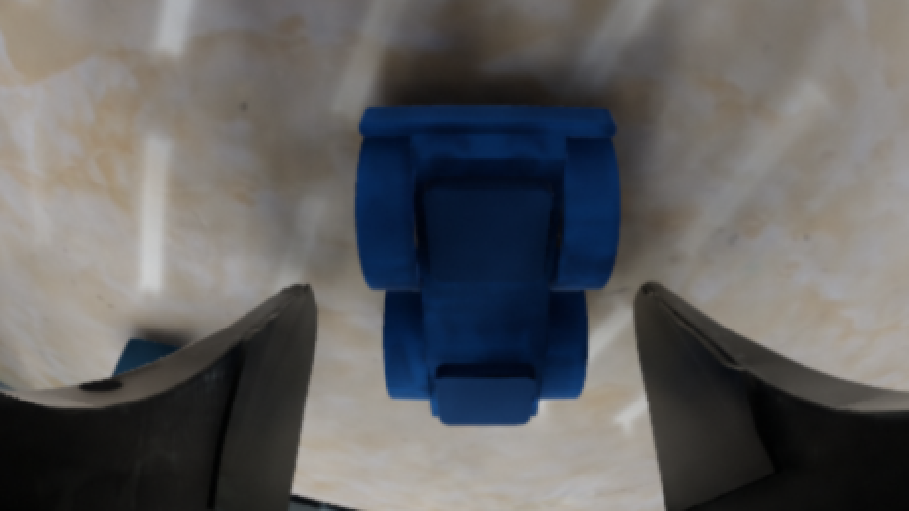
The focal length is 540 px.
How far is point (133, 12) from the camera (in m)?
0.104
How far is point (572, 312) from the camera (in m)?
0.139
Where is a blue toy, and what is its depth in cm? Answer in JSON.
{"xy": [505, 306], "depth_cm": 13.3}
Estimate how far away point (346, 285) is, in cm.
16.2
